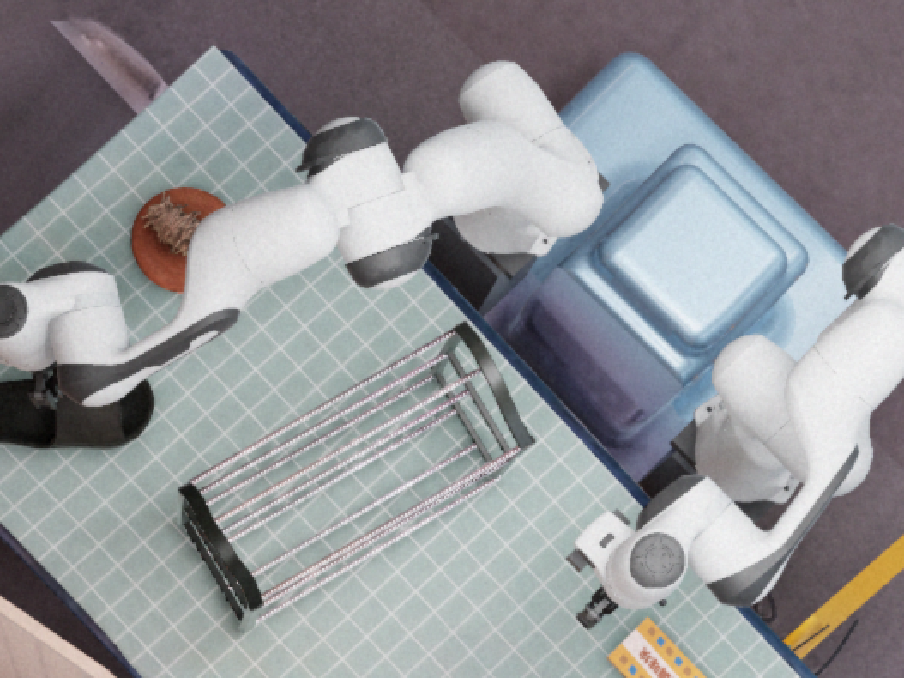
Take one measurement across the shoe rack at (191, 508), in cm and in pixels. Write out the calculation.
Real size: about 48.7 cm
Edge pixels: (205, 563), (507, 387)
Apparent size = sqrt((507 - 205)^2 + (563 - 387)^2) = 350 px
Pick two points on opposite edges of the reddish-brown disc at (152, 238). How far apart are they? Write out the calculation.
Real size: about 12.8 cm
Edge pixels: (141, 207), (173, 291)
Apparent size = sqrt((173 - 141)^2 + (291 - 207)^2) = 90 px
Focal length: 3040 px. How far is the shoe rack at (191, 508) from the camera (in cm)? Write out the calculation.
Distance = focal length * real size / apparent size = 3040 * 48.7 / 350 = 423.0 cm
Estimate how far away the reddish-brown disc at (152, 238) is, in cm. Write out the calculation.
Distance = focal length * real size / apparent size = 3040 * 12.8 / 90 = 432.4 cm
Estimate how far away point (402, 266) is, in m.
3.81
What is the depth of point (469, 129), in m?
3.89
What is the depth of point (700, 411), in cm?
441.2
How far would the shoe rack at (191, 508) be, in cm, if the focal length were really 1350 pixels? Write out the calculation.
Distance = focal length * real size / apparent size = 1350 * 48.7 / 350 = 187.8 cm
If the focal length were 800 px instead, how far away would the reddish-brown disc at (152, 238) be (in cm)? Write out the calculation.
Distance = focal length * real size / apparent size = 800 * 12.8 / 90 = 113.8 cm
